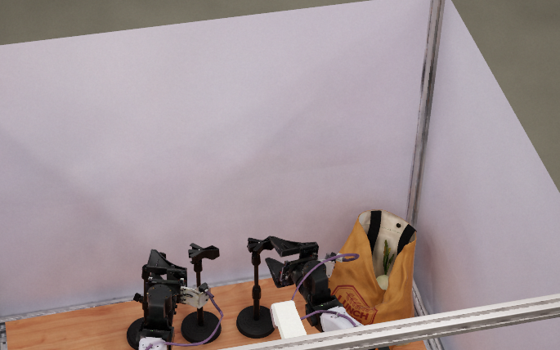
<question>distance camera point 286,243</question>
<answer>Somewhere near 3.11 m.</answer>
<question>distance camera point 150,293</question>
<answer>Somewhere near 2.90 m.</answer>
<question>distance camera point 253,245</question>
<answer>Somewhere near 3.14 m.</answer>
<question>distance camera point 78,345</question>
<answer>Somewhere near 3.29 m.</answer>
